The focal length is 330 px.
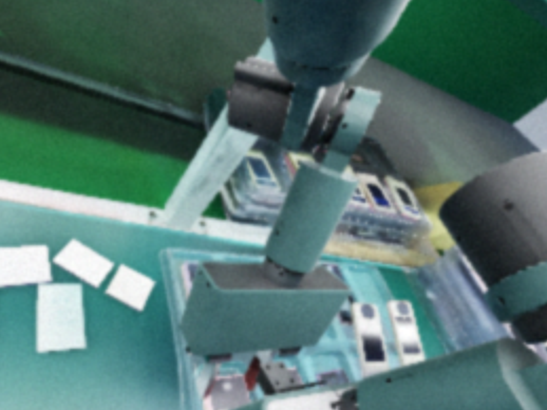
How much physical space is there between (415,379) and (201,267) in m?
0.16

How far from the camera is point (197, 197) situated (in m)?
0.45

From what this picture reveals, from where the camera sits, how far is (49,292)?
12.14 inches

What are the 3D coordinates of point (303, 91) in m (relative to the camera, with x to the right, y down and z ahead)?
(0.011, -0.066, 0.226)

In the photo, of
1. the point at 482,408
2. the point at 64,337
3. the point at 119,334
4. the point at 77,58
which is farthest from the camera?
the point at 77,58

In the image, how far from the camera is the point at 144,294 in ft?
1.25

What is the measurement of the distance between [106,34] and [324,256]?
0.69 meters

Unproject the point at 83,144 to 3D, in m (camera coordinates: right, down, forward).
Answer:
(-0.322, -0.100, 0.507)

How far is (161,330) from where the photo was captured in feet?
1.21

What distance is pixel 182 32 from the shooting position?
0.98 metres

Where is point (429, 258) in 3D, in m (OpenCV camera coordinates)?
(0.316, 0.133, 0.868)

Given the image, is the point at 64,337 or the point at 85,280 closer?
the point at 64,337

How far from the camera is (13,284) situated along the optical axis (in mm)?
290

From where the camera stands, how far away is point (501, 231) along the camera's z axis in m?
0.18

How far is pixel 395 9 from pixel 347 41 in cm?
1.8

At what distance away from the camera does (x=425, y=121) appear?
1711 mm

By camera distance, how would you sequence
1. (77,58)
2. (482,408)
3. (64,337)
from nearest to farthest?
(482,408)
(64,337)
(77,58)

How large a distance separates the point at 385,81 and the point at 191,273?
5.363ft

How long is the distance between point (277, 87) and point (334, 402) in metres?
0.22

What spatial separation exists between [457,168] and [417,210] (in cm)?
77.2

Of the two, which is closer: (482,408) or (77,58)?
(482,408)

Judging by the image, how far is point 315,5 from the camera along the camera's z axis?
136 mm
